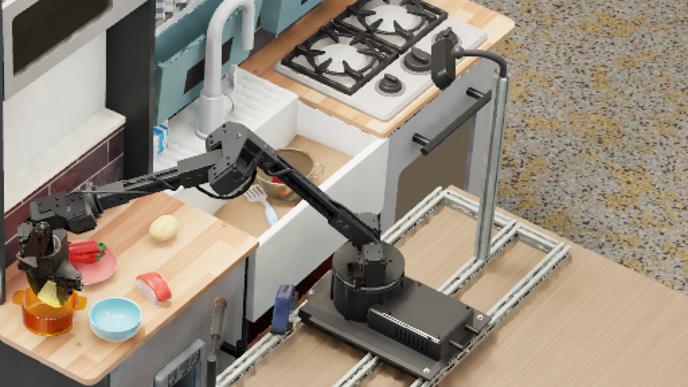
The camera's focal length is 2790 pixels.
Find the depth of the blue bowl seen at column 116, row 311.
3.88 meters.
So how far away from us is point column 151, row 24 in this picture?
3.92 meters.
If you measured from the camera, would point column 628, row 175 or the tap spout seen at column 212, row 40 be closer?
The tap spout seen at column 212, row 40.
